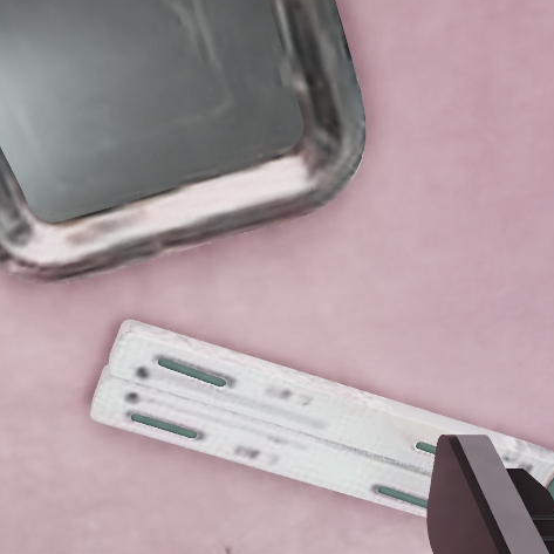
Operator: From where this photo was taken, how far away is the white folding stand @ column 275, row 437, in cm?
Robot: Roughly 48.0 cm
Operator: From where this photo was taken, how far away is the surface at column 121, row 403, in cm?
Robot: Roughly 46.0 cm
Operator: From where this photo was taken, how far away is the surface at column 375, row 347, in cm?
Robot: Roughly 47.0 cm
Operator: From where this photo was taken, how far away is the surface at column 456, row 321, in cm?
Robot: Roughly 46.4 cm
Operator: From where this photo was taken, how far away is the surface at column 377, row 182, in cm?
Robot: Roughly 42.0 cm
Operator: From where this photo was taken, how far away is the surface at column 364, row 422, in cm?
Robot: Roughly 47.9 cm
